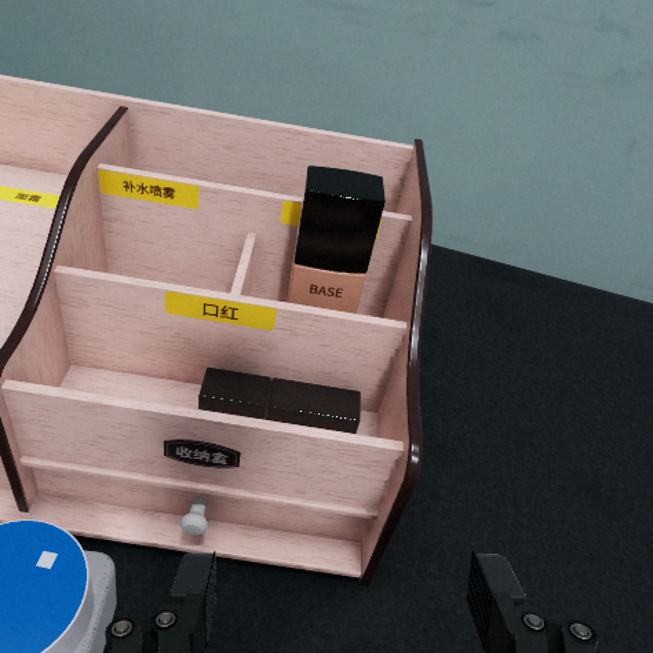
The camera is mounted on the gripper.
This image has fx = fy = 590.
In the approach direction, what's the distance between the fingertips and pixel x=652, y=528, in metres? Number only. 0.143
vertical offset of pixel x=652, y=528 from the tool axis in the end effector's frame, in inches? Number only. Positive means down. 3.5
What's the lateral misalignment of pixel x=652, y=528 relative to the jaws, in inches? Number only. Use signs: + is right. 7.2
